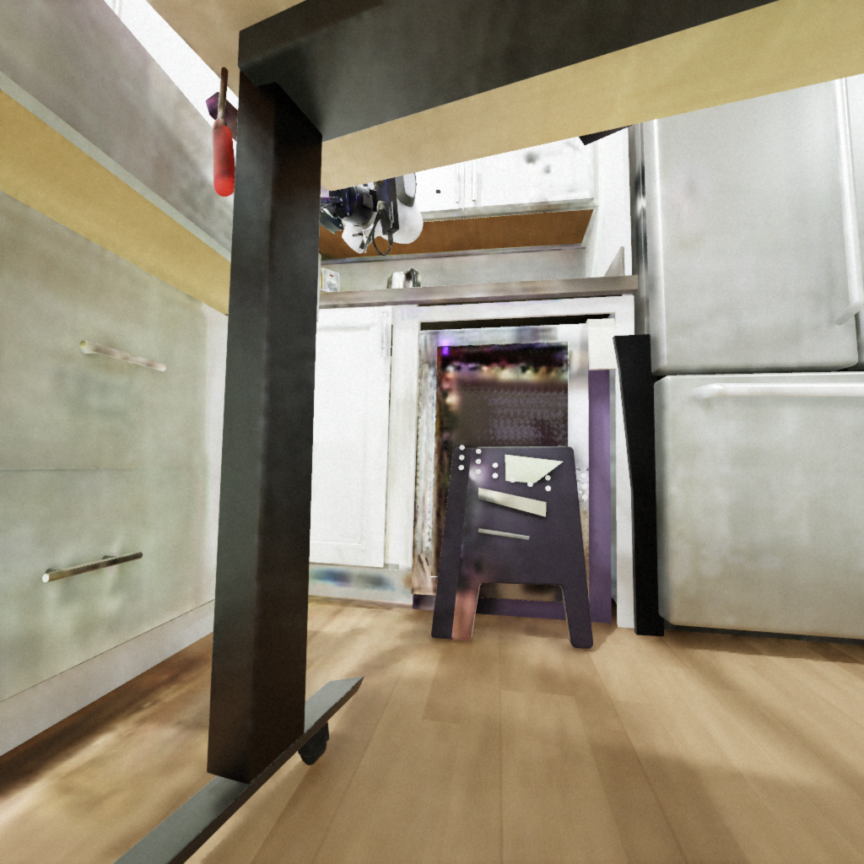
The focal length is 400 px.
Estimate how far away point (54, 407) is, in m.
0.53
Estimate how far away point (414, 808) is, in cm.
47.8
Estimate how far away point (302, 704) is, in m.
0.46
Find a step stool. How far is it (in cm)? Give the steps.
Location: (526, 515)
Edge pixels: (443, 538), (583, 548)
Size in pixels = sqrt((583 - 443)^2 + (548 - 538)^2) = 140 px
Actual size ≈ 33.9 cm
Depth = focal length * actual size / size in pixels = 400 * 33.9 / 140 = 96.9 cm
